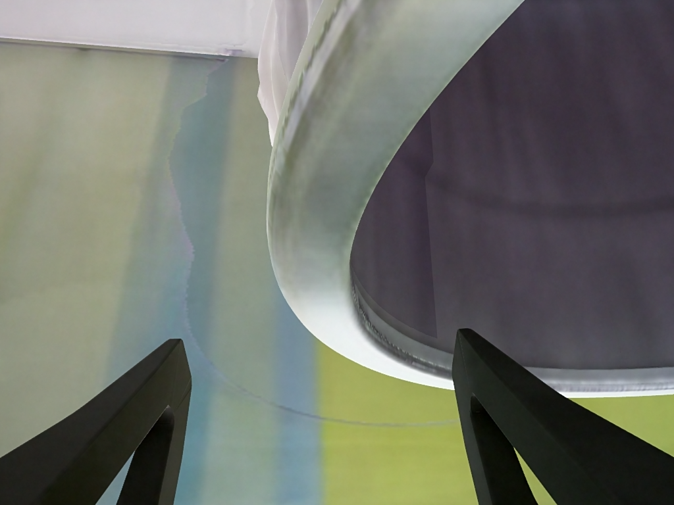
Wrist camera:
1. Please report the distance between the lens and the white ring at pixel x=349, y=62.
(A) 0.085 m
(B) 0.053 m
B
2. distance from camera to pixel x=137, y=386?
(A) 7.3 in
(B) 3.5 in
B
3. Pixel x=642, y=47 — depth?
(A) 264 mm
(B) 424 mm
A
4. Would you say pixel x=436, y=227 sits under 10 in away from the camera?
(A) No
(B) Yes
B
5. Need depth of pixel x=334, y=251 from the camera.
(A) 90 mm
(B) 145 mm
A
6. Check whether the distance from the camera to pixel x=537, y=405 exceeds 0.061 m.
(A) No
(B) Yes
B
